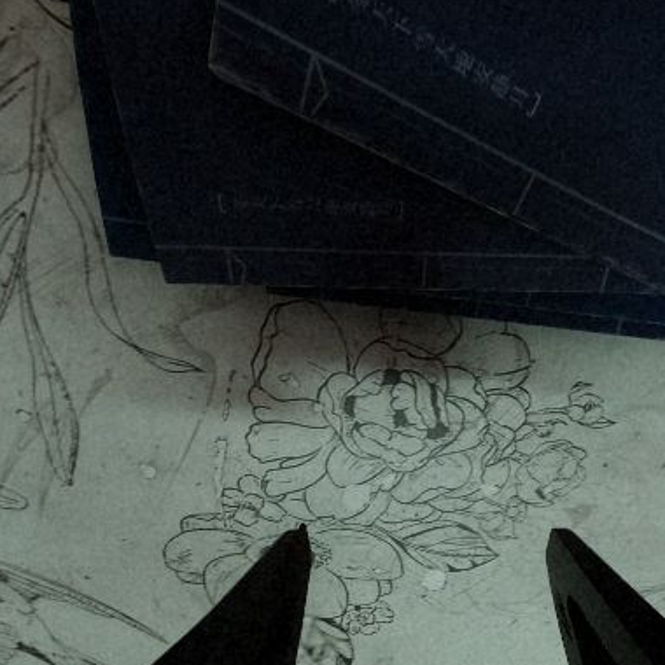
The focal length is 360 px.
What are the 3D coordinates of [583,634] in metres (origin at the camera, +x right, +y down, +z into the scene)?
(0.056, 0.068, 0.061)

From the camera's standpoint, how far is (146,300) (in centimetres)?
13.8

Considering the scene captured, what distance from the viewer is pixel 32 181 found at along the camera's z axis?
0.446 feet

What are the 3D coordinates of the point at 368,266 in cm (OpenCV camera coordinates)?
(1.2, -1.5, 9.8)

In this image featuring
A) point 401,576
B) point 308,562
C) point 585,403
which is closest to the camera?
point 308,562

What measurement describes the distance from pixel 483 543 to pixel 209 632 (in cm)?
12.3

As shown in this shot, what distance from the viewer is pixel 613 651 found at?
0.156ft

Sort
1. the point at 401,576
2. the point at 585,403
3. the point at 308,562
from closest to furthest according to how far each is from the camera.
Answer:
the point at 308,562
the point at 585,403
the point at 401,576

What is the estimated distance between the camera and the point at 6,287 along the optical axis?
0.143 meters

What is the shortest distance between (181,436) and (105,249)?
6.6 centimetres

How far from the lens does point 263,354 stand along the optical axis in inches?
5.33

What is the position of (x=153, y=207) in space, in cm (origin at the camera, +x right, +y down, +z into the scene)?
(-3.8, -2.6, 10.2)

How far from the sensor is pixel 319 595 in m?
0.151

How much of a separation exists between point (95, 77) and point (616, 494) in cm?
21.4

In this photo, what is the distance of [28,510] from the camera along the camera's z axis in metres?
0.159

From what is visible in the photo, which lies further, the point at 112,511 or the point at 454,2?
the point at 112,511

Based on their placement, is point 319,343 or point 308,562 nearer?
point 308,562

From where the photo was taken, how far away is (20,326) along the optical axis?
145 millimetres

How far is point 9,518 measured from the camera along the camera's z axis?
16.1 cm

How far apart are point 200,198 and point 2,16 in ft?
0.257

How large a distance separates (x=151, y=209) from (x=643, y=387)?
169mm

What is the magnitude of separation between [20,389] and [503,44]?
0.175 m
